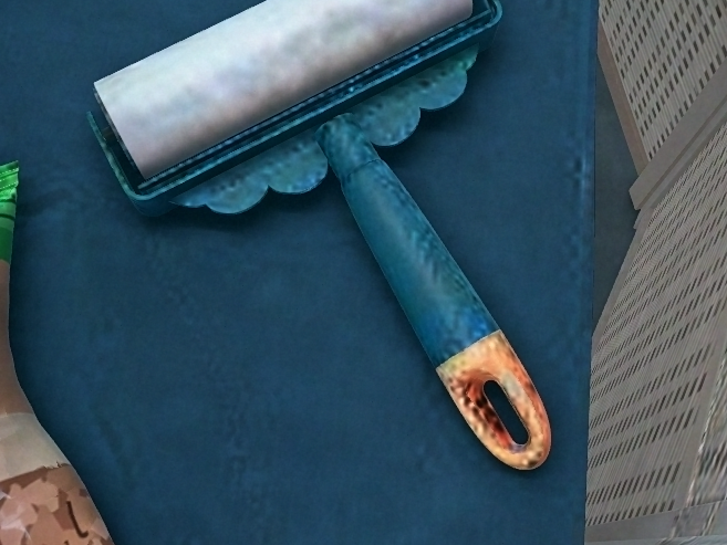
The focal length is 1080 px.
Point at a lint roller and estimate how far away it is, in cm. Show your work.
Position in the image: (428, 0)
Endpoints: (265, 1), (463, 417)
Apparent span = sqrt((463 - 265)^2 + (417 - 1)^2) = 461 px
True span ≈ 18.6 cm
Distance from the camera = focal length * true span / apparent span = 1080 * 18.6 / 461 = 43.6 cm
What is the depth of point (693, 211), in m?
0.89
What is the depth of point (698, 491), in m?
0.49
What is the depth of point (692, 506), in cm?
47.2
